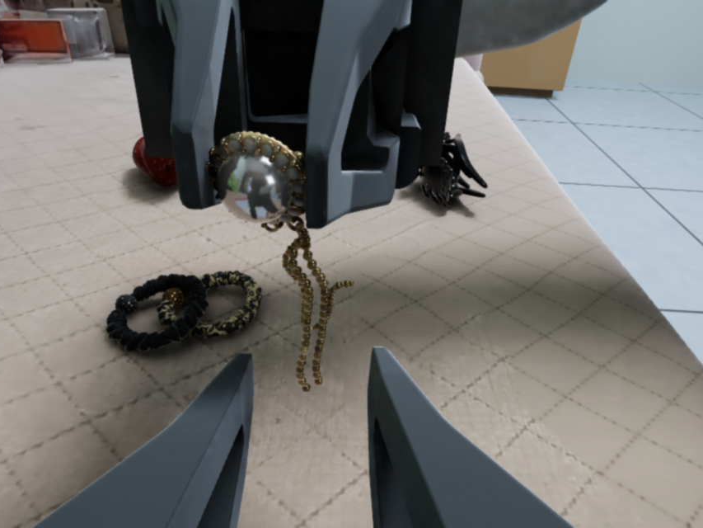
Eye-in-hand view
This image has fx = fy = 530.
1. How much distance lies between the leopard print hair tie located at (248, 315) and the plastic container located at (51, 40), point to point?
69.6 cm.
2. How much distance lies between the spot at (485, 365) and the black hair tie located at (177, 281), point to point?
18.6 cm.
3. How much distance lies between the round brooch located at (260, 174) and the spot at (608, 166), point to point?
180.7 cm.
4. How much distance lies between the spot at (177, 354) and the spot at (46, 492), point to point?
9.1 cm.
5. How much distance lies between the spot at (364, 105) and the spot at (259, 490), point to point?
16.5 cm.
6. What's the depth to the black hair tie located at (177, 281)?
32.0 cm.
